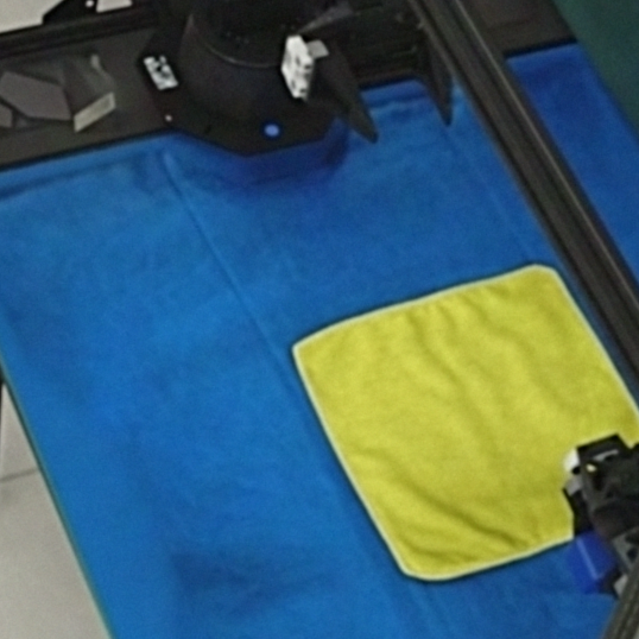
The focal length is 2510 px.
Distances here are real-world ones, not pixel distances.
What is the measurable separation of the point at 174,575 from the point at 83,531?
0.294ft

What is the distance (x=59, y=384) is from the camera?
7.582ft

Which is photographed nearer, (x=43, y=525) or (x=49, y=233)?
(x=49, y=233)

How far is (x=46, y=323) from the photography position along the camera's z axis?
7.713 feet

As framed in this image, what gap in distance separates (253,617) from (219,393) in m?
0.24

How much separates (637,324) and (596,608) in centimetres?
114.3

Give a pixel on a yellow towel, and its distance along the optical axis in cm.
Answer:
[455,369], 237.9 cm

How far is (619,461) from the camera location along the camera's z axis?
201.3cm

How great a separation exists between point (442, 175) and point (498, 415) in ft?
0.97

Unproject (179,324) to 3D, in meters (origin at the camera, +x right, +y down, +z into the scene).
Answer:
(-0.131, 0.005, 2.371)

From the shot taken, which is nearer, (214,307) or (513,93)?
(513,93)

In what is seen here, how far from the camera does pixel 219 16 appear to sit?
7.927 ft

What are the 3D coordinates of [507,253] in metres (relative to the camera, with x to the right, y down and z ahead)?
(0.186, -0.065, 2.479)

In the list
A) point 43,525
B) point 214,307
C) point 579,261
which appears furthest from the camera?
point 43,525

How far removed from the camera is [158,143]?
2.48 metres

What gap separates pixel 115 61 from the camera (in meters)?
2.56

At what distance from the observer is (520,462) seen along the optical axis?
2.33 m

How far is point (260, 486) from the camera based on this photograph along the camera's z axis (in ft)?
7.46
